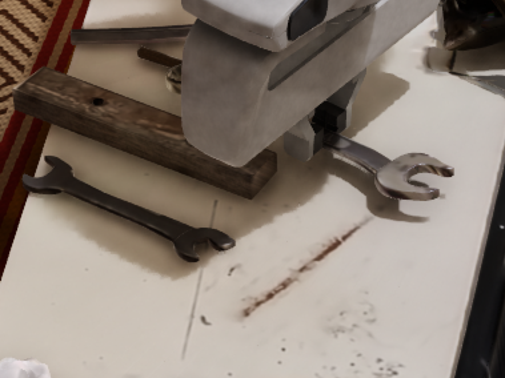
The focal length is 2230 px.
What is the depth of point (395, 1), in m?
1.263
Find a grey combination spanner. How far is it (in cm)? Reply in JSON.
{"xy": [404, 169], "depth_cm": 125.3}
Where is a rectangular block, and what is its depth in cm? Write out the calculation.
Position in the image: (165, 145)
Opposite edges: (134, 155), (153, 106)
Size in pixels = √((153 − 134)² + (155 − 106)²) = 53 px
Actual size ≈ 3.2 cm
Depth = focal length × actual size ÷ size in pixels = 2230 × 3.2 ÷ 53 = 134.6 cm
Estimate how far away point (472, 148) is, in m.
1.302
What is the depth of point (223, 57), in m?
1.158
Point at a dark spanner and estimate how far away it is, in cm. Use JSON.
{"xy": [52, 180], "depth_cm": 126.0}
